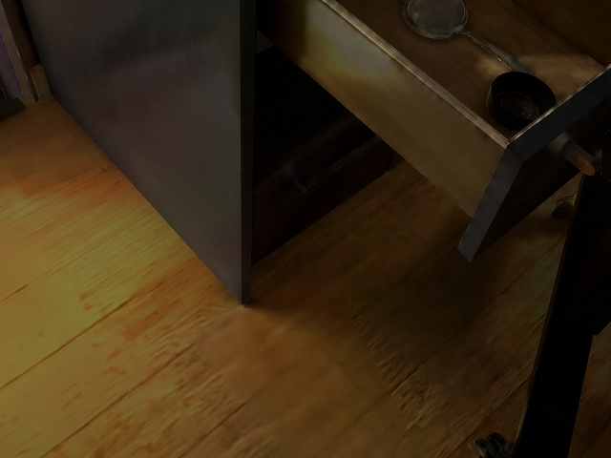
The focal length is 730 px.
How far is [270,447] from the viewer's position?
45.58 inches

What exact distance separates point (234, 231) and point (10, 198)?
1.705 feet

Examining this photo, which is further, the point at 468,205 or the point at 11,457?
the point at 11,457

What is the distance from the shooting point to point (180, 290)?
4.247ft

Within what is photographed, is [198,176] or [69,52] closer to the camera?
[198,176]

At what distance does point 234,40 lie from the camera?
2.555 feet

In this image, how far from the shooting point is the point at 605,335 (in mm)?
1308

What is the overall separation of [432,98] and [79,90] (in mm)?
870

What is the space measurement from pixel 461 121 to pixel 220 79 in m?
0.331

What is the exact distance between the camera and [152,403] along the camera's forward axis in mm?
1182

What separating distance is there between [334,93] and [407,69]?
4.99 inches

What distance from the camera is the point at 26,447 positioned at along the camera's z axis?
112.9cm

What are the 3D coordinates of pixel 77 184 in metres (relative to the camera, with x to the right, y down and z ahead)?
(-0.434, -0.085, 1.400)

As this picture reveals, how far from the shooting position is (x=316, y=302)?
130.1 cm

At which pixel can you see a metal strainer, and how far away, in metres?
[448, 13], 0.794 metres

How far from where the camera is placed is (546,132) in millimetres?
597

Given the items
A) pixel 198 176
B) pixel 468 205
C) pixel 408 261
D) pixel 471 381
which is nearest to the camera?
pixel 468 205

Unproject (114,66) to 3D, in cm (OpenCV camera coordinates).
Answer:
(-29.2, -24.8, 111.9)
